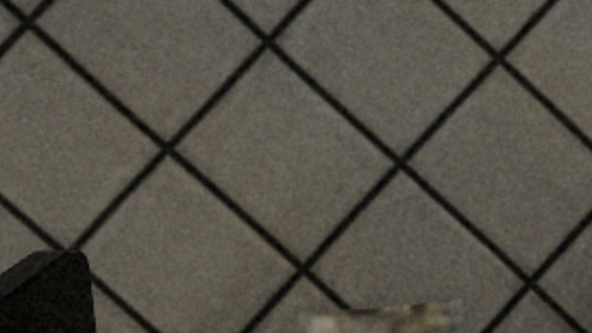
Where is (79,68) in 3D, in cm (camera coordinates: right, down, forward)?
(-5.5, -2.5, 21.3)

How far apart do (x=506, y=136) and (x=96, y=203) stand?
0.109 meters

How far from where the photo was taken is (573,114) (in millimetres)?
202

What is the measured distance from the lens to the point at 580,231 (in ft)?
0.664

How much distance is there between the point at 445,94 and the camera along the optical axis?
0.205 metres

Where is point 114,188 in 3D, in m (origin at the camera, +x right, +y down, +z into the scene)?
(-0.046, 0.006, 0.213)

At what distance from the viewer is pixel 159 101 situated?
21.2 centimetres

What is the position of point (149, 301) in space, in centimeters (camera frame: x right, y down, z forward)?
(-3.7, 3.5, 21.3)

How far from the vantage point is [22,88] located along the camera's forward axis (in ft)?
0.704

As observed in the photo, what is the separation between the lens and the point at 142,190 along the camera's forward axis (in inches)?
8.36

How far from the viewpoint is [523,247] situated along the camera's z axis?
0.668 feet

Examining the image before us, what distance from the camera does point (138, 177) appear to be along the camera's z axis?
212 mm

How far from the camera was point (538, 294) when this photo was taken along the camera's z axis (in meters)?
0.204
